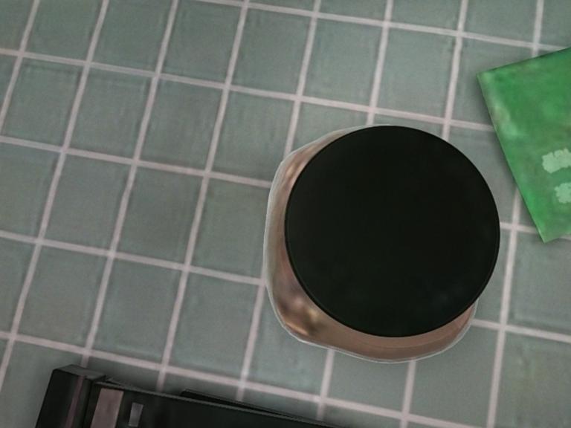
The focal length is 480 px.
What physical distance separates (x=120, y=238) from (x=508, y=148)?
19.5 cm

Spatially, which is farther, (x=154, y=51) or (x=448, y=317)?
(x=154, y=51)

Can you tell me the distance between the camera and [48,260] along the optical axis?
0.237m

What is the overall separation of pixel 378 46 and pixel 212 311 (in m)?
0.158

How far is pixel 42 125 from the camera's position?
249mm

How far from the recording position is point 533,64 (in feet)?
0.771

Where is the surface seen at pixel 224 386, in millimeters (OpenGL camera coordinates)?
(-29, -80, -222)

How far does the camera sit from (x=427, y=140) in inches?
5.79

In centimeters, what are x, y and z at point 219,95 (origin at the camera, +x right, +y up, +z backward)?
(-3.4, 6.1, -24.6)

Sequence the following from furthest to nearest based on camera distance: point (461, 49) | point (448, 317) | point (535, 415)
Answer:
point (461, 49) → point (535, 415) → point (448, 317)

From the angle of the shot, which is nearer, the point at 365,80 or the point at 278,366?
the point at 278,366

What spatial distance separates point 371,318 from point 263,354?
0.098m

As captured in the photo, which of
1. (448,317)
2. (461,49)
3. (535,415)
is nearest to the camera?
(448,317)

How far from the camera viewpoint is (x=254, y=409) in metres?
0.212

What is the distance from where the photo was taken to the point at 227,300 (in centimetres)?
22.8

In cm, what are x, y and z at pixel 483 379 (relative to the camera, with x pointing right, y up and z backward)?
(9.0, -7.5, -21.6)

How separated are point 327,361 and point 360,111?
0.123 meters

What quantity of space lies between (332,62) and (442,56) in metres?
0.056

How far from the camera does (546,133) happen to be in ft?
0.746

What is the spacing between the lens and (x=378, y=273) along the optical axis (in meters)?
0.141

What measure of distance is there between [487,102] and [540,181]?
4.6 cm

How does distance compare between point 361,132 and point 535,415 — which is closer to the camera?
point 361,132

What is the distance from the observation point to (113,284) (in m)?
0.233
